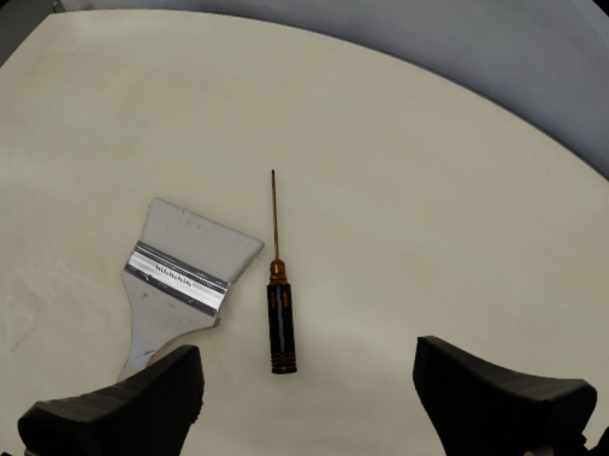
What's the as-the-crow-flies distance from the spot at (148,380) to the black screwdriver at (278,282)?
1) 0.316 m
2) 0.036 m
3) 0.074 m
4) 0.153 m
4

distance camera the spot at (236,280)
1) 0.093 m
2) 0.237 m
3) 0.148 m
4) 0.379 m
2

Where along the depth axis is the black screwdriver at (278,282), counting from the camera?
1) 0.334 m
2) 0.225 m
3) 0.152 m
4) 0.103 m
2

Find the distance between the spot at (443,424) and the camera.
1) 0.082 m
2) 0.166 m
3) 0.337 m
1

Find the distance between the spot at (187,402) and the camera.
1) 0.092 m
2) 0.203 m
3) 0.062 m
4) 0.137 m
1

